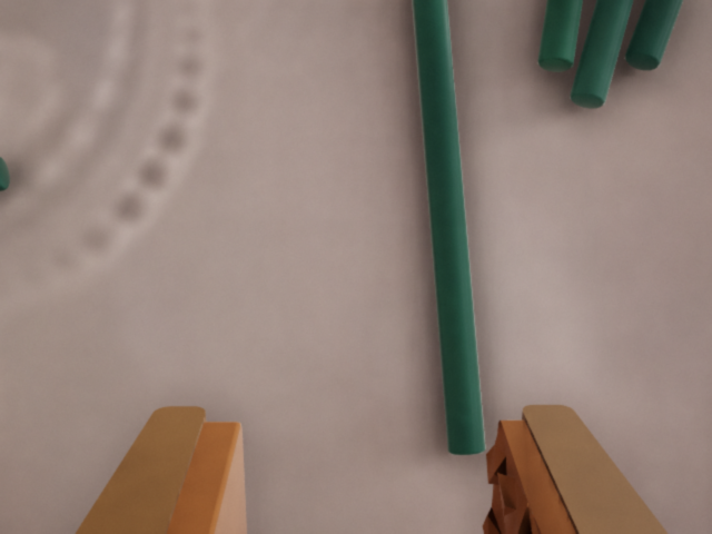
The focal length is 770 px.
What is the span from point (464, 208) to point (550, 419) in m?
0.047

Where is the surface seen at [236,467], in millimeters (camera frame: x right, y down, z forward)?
(-9, 16, 60)

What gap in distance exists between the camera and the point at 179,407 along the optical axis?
0.065 meters

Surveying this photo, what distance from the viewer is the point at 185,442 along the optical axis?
0.195ft

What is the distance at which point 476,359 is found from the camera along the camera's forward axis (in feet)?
0.337

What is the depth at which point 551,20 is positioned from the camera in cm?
10.8

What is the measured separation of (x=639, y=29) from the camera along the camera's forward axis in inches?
4.29

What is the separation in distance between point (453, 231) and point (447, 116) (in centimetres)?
1.6

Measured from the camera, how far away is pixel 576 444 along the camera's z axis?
0.195 ft

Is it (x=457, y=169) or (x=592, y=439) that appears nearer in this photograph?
(x=592, y=439)

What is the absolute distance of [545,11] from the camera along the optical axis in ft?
0.361

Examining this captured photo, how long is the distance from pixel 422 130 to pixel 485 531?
0.059 metres

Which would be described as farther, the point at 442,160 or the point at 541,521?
the point at 442,160

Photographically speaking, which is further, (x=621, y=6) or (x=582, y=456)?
(x=621, y=6)

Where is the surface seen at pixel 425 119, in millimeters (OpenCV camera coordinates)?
(10, -20, 107)

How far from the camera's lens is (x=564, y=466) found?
56 mm

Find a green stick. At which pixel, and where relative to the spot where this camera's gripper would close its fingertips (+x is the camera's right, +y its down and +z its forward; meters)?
(452, 207), offset (0.012, -0.026, 0.038)
